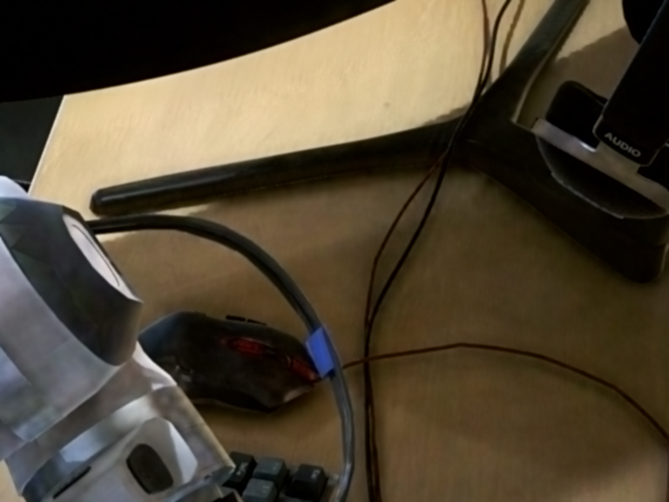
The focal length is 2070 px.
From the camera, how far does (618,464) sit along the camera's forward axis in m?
1.263

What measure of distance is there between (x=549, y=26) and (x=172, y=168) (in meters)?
0.324

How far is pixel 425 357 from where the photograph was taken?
52.25 inches

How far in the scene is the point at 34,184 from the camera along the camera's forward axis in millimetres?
1445

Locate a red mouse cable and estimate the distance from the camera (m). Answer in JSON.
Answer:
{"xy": [535, 355], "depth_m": 1.314}

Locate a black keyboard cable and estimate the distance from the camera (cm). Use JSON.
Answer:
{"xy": [436, 187], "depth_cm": 142.7}

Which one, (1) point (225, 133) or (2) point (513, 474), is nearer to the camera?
(2) point (513, 474)

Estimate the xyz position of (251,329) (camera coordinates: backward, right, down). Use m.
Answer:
(-1.297, -0.052, 0.050)

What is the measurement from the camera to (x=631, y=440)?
4.193ft

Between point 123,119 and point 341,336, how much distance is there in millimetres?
271

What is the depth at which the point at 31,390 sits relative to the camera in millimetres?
838

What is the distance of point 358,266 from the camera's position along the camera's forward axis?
1390 millimetres

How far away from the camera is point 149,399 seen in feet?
3.026

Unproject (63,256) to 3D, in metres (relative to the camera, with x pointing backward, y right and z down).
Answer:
(-0.842, -0.111, 0.002)

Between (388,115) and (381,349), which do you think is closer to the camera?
(381,349)

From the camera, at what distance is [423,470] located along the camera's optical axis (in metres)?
1.256

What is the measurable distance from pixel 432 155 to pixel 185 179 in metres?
0.176

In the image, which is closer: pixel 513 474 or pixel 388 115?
pixel 513 474

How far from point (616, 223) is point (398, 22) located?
30.8 centimetres
